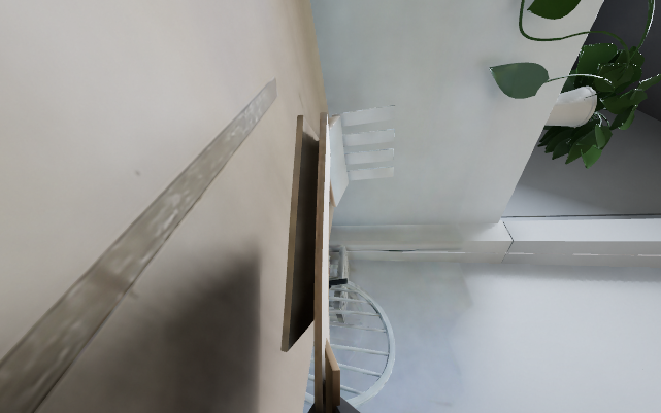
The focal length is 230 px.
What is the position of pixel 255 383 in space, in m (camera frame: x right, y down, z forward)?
(-0.090, 0.200, 0.250)

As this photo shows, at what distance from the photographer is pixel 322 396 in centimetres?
8.0

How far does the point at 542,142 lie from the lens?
982 millimetres

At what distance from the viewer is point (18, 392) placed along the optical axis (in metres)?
0.078

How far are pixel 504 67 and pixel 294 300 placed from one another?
0.885 m

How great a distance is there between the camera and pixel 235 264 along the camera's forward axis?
0.224m

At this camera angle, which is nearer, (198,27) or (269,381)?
(198,27)

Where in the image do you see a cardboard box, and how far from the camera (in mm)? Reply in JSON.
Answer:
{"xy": [300, 314], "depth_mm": 96}

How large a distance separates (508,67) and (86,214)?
0.927 meters

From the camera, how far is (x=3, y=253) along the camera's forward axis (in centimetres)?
7.7

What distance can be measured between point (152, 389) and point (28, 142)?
14.8cm

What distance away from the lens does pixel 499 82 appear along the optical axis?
28.59 inches

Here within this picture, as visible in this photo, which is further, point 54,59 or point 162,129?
point 162,129

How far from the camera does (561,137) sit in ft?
3.048

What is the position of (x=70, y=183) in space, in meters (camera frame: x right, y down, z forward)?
(-0.123, -0.011, 0.099)

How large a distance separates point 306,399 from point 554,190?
5.626 ft

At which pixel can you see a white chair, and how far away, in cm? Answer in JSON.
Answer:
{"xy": [388, 370], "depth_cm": 71.9}

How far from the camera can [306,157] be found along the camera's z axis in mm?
100
